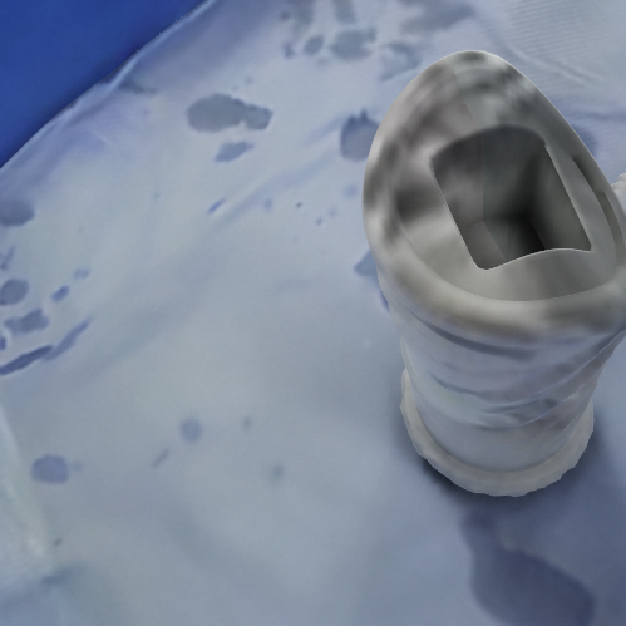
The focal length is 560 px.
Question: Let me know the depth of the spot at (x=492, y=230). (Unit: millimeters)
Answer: About 131 millimetres

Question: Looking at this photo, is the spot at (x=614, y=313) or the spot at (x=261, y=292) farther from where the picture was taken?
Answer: The spot at (x=261, y=292)

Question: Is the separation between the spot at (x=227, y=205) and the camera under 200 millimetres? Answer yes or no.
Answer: No

